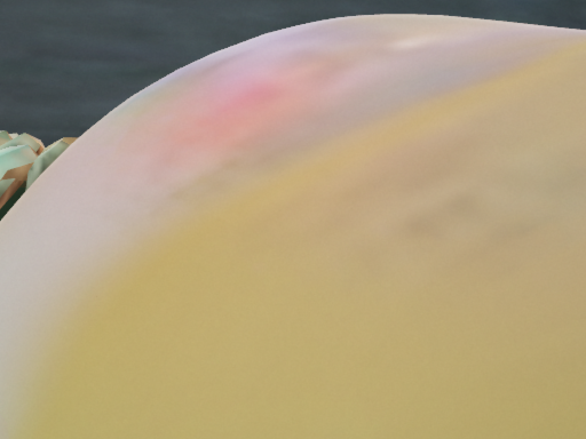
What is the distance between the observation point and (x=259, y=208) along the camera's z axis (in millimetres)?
221

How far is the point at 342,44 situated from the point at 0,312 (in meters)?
0.036

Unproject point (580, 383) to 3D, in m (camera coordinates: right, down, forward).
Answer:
(0.020, 0.011, 0.210)

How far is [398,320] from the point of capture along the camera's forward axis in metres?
0.212

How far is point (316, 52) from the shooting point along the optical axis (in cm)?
24.4

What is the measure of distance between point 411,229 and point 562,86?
0.020 meters

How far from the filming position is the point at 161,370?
0.213 meters

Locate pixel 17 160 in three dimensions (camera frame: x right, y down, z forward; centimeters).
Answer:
(-3.5, -0.7, 39.2)

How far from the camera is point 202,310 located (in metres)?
0.215

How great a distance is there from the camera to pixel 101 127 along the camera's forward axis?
25.0 cm

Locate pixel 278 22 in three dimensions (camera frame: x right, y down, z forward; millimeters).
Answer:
(-2, -33, 512)

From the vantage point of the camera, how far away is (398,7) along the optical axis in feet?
1.707

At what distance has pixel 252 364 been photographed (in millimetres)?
211

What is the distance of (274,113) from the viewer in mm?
234
